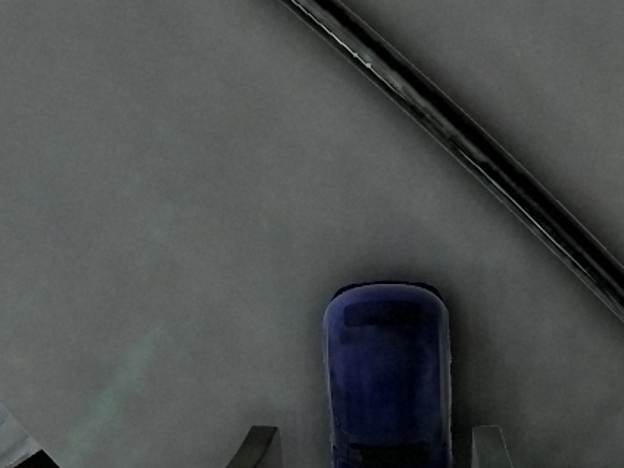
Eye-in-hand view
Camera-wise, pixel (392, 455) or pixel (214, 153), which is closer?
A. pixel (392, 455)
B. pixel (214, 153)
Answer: A.
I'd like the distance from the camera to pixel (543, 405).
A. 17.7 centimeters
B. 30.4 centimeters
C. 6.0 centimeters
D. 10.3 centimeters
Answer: A.
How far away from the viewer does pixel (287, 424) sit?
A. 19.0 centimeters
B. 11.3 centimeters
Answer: A.
